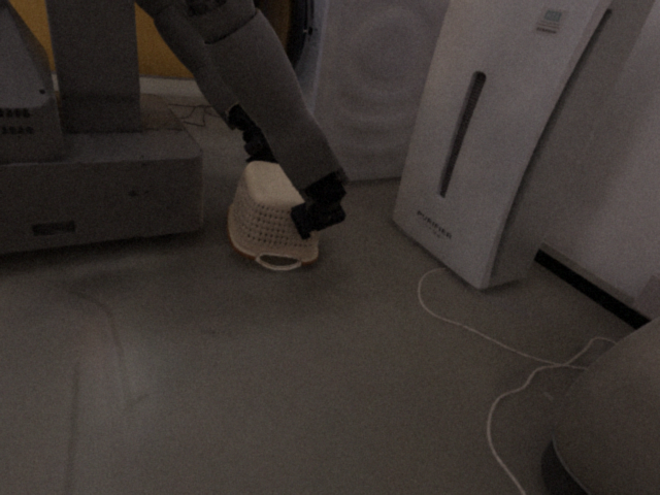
**What is the distance between the camera and the white air purifier @ (547, 81)?**
It's 85 centimeters away.

**How much farther from the camera is the cream laundry basket @ (282, 196) than the spot at pixel (340, 372)?**
I'd say 20 centimeters.

**Which has the larger depth value, the spot at pixel (653, 455) or the spot at pixel (0, 456)?**
The spot at pixel (0, 456) is farther.

**Is the spot at pixel (213, 205) further away from the camera than the spot at pixel (369, 183)?**
No.

**In this picture, how far from the camera is the spot at pixel (404, 269)?**
The camera is 115 centimeters from the spot at pixel (404, 269).

**How far apart, point to point, are the cream laundry basket @ (282, 196) and the spot at pixel (194, 393)?**
Roughly 48 centimeters.

